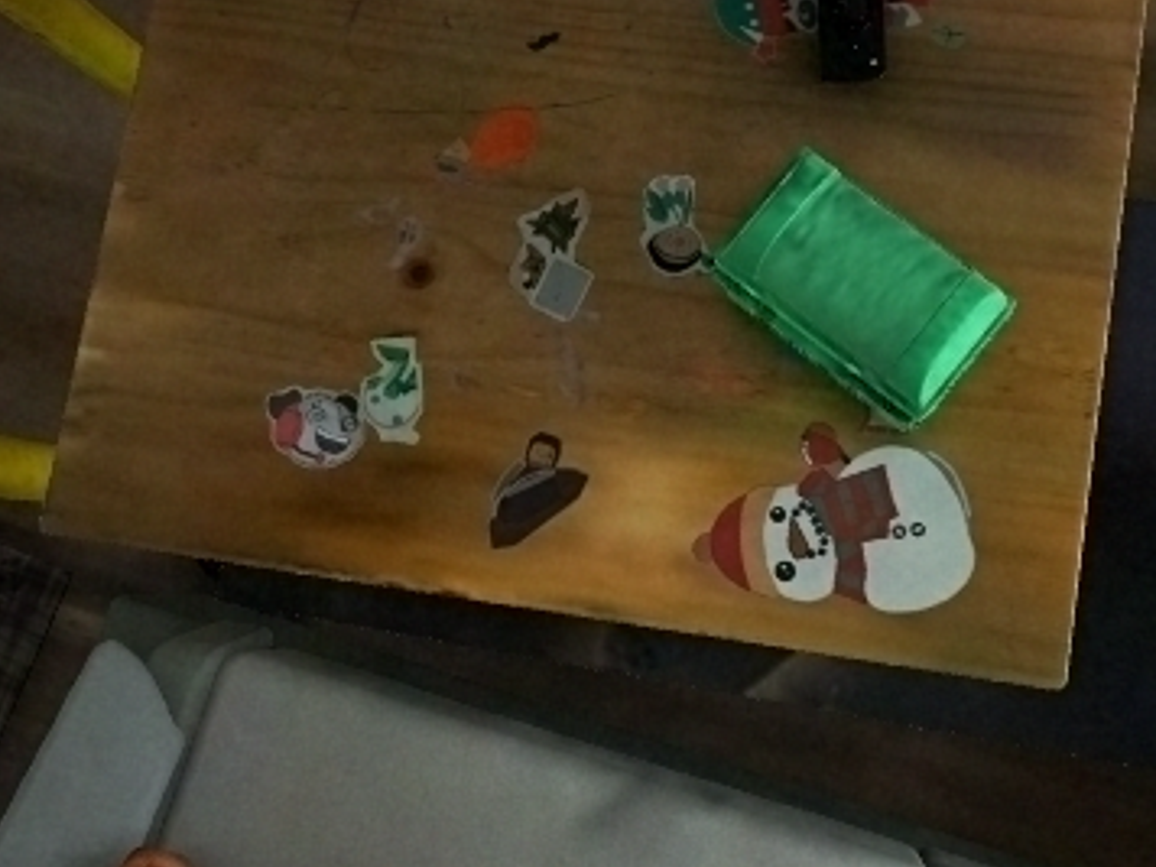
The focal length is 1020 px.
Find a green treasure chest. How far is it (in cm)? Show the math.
Position in the image: (826, 254)
Edge pixels: (753, 207), (963, 370)
Size in the image = √((963 - 753)² + (370 - 207)²) = 266 px
Actual size ≈ 13.0 cm
Distance from the camera = focal length · actual size / size in the image = 1020 · 13.0 / 266 = 49.8 cm
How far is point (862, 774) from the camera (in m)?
1.472
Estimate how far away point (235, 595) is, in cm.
114.0
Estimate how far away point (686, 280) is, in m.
0.593
